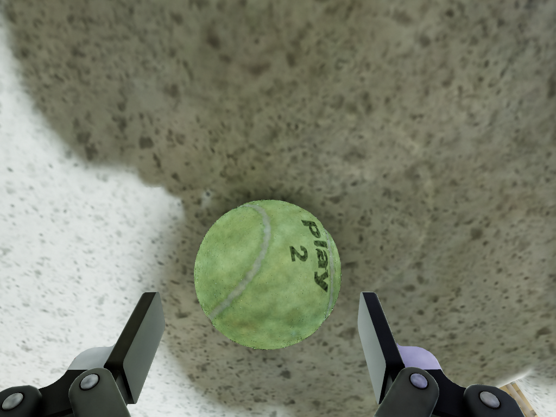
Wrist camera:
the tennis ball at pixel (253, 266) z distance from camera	11.9 cm
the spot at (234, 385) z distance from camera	22.6 cm
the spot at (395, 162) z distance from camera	16.4 cm
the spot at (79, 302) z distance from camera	19.9 cm
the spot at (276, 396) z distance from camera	22.9 cm
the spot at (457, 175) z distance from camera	16.7 cm
